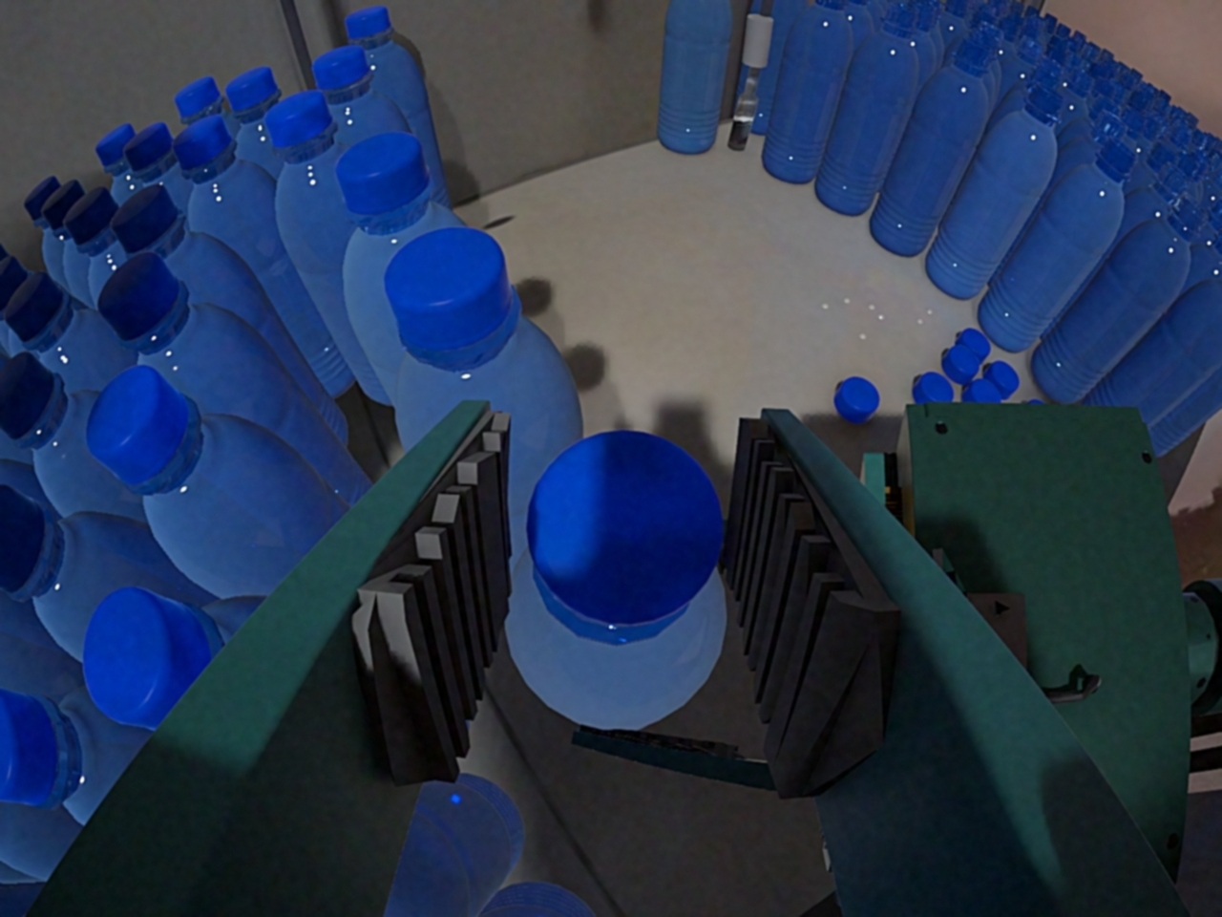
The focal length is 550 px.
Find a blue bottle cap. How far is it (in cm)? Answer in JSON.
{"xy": [661, 543], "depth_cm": 7.5}
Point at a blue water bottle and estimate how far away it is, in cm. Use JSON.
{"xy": [1009, 159], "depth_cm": 27.5}
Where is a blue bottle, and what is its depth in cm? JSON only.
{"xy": [1111, 302], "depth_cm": 26.0}
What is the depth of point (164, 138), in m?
0.188
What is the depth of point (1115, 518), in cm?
11.1
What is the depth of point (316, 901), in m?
0.023
